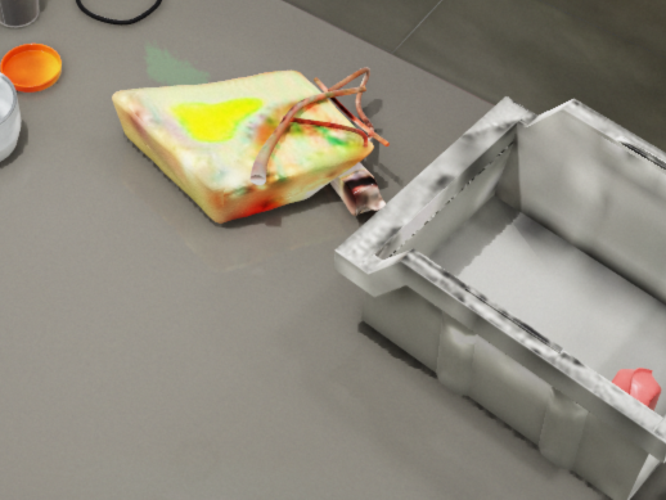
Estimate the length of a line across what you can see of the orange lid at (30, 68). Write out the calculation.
True size: about 7.2 cm
Edges: (0, 68), (61, 68)
Size in pixels = 61 - 0 = 61 px
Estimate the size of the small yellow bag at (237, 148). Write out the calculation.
True size: about 24.0 cm
Edges: (151, 159), (374, 131)
Size in pixels = sqrt((374 - 151)^2 + (159 - 131)^2) = 225 px
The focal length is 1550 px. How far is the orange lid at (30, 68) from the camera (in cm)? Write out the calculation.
Distance from the camera = focal length * true size / size in pixels = 1550 * 7.2 / 61 = 183.0 cm
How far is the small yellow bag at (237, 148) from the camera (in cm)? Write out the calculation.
Distance from the camera = focal length * true size / size in pixels = 1550 * 24.0 / 225 = 165.3 cm
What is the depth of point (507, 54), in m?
3.078
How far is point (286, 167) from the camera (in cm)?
159.4
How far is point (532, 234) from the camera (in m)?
1.621
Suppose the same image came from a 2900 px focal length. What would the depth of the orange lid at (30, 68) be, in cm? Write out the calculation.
Distance from the camera = focal length * true size / size in pixels = 2900 * 7.2 / 61 = 342.3 cm
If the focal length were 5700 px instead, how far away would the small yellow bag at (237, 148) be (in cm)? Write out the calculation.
Distance from the camera = focal length * true size / size in pixels = 5700 * 24.0 / 225 = 608.0 cm
